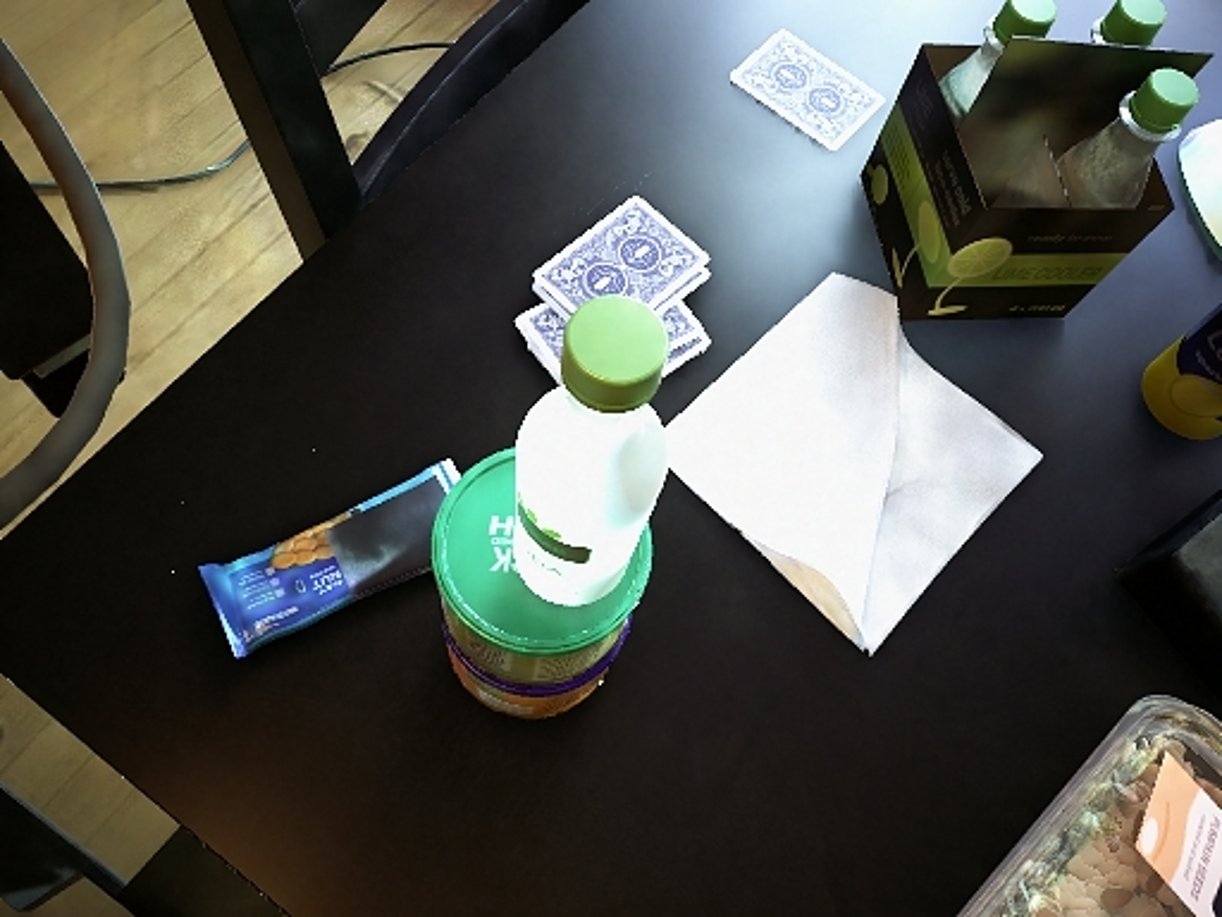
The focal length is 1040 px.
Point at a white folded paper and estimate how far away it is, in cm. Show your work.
Pixel: (908, 452)
Edges: (749, 351), (958, 549)
Apparent size = √((958 - 749)² + (549 - 351)²) = 288 px
Physical size ≈ 16.0 cm
Distance from the camera = focal length · physical size / apparent size = 1040 · 16.0 / 288 = 57.8 cm
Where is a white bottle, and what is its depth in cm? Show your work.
Pixel: (578, 521)
Edges: (516, 485), (651, 512)
Apparent size = √((651 - 516)² + (512 - 485)²) = 138 px
Physical size ≈ 4.3 cm
Distance from the camera = focal length · physical size / apparent size = 1040 · 4.3 / 138 = 32.4 cm
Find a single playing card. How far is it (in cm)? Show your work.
Pixel: (788, 84)
Edges: (755, 52), (861, 126)
Apparent size = √((861 - 755)² + (126 - 52)²) = 129 px
Physical size ≈ 8.8 cm
Distance from the camera = focal length · physical size / apparent size = 1040 · 8.8 / 129 = 70.9 cm
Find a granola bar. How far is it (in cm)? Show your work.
Pixel: (395, 543)
Edges: (327, 520), (361, 599)
Apparent size = √((361 - 327)² + (599 - 520)²) = 86 px
Physical size ≈ 4.4 cm
Distance from the camera = focal length · physical size / apparent size = 1040 · 4.4 / 86 = 53.2 cm
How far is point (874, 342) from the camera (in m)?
0.602
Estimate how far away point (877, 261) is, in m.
0.643
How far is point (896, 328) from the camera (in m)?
0.597
